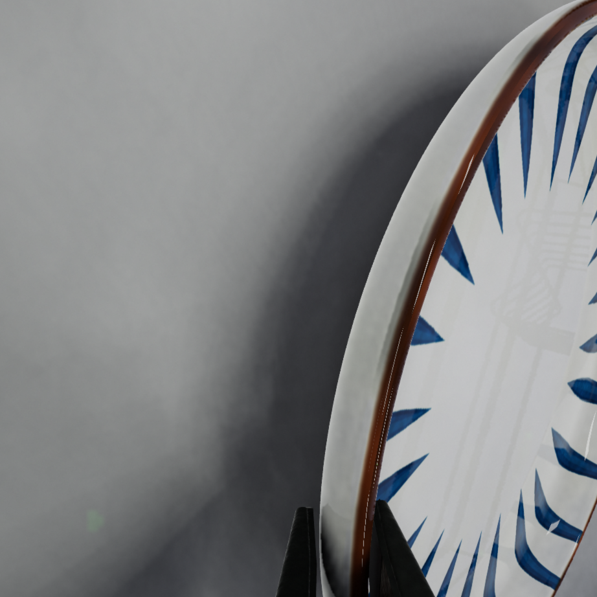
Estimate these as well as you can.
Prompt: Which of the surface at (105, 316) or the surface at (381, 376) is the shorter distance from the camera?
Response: The surface at (381, 376)

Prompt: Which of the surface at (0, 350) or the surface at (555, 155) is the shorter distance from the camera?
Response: The surface at (0, 350)

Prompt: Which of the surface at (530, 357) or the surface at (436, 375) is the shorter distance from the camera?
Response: The surface at (436, 375)

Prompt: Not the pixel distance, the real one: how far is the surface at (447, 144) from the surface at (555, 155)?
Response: About 74 millimeters

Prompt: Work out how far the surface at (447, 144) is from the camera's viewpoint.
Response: About 102 millimeters

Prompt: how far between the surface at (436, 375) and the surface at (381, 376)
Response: About 47 millimeters

